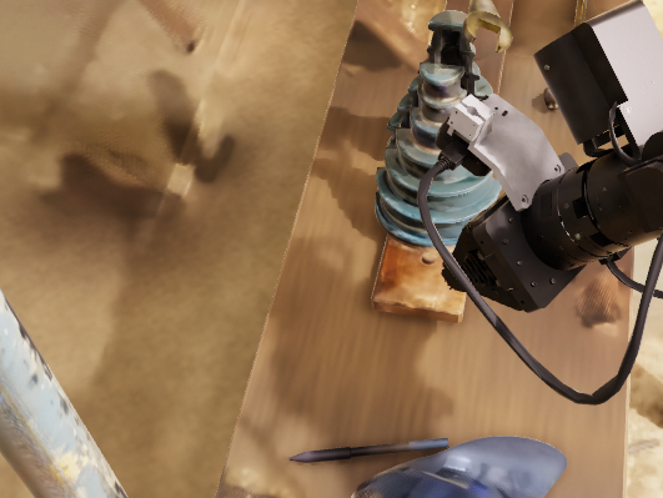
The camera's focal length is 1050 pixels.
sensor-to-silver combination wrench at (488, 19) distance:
31.5 in
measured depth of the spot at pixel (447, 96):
33.4 in
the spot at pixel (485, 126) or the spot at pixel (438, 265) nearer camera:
The spot at pixel (485, 126)
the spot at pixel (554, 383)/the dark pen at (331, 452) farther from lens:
The dark pen at (331, 452)
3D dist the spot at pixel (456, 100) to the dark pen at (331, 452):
11.7 in
